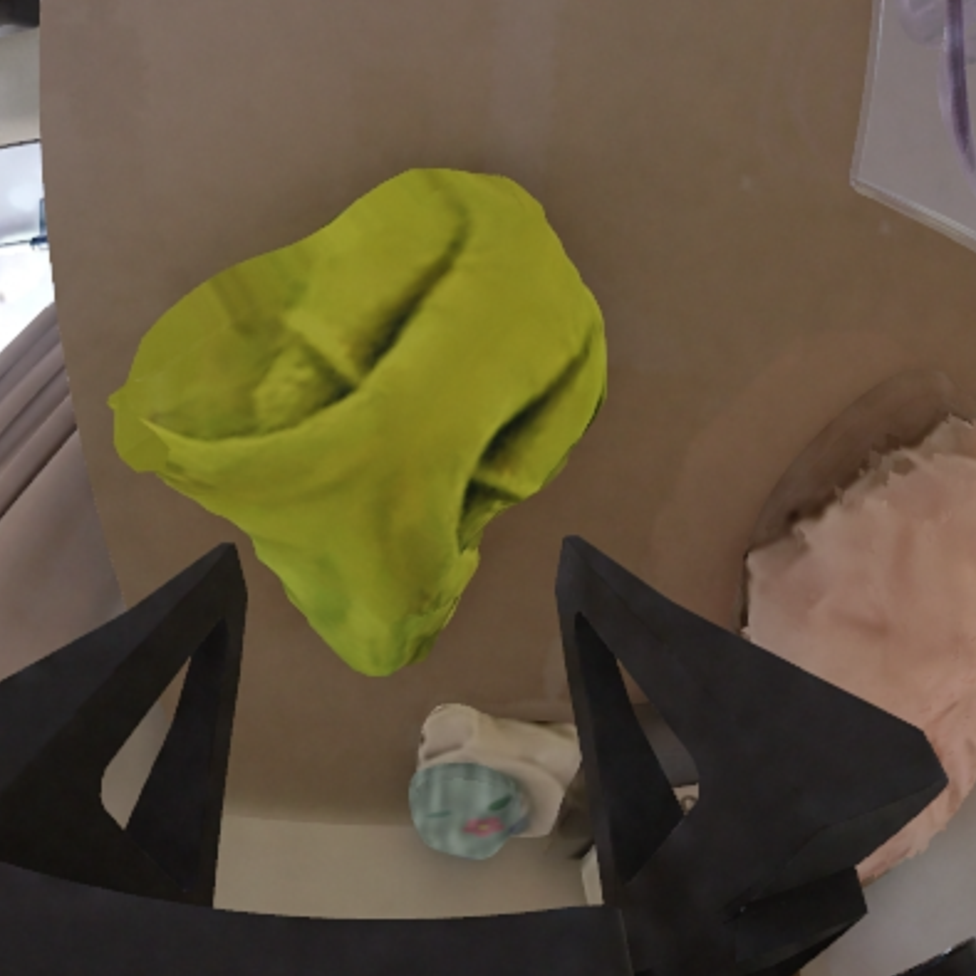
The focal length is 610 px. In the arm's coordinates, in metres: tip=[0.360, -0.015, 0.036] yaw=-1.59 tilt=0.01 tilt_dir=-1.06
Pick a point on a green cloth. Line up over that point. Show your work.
Green cloth: at (370, 496)
Going straight down, the gripper lands at: (398, 450)
Offset right in the picture: about -0.008 m
Offset up in the picture: about -0.013 m
Picture right, in the arm's axes = (cos(yaw), sin(yaw)) = (cos(-1.59), sin(-1.59)) = (-0.019, -1.000)
Picture up, in the arm's axes = (-sin(yaw), cos(yaw)) = (1.000, -0.019)
Move = offset right * picture right + offset up * picture up = -0.008 * (-0.019, -1.000) + (-0.013) * (1.000, -0.019) = (-0.013, 0.008) m
New position = tip + move = (0.360, -0.015) + (-0.013, 0.008) = (0.347, -0.007) m
Length of the move = sqrt((-0.013)^2 + 0.008^2) = 0.015 m
Lined up to begin with (within 0.02 m)? 0.015 < 0.02, so yes
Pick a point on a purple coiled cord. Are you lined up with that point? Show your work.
Purple coiled cord: at (957, 63)
Going straight down, the gripper lands at: (398, 450)
Offset right in the picture: about 0.141 m
Offset up in the picture: about 0.117 m
Picture right, in the arm's axes = (cos(yaw), sin(yaw)) = (cos(-1.59), sin(-1.59)) = (-0.019, -1.000)
Picture up, in the arm's axes = (-sin(yaw), cos(yaw)) = (1.000, -0.019)
Move = offset right * picture right + offset up * picture up = 0.141 * (-0.019, -1.000) + 0.117 * (1.000, -0.019) = (0.114, -0.143) m
New position = tip + move = (0.360, -0.015) + (0.114, -0.143) = (0.474, -0.158) m
Length of the move = sqrt(0.114^2 + (-0.143)^2) = 0.183 m
Lined up (within 0.02 m)? 0.183 >= 0.02, so no
